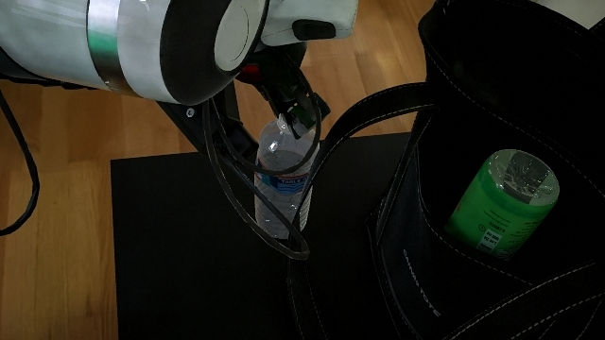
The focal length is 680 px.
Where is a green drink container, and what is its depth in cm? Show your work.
Pixel: (518, 175)
Endpoints: (471, 181), (538, 225)
Apparent size = sqrt((538 - 471)^2 + (225 - 181)^2) = 80 px
True size: about 6.5 cm
Depth = focal length * true size / apparent size = 680 * 6.5 / 80 = 55.2 cm
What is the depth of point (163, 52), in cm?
36.9
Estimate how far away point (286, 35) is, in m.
0.500
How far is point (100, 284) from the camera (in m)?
1.254
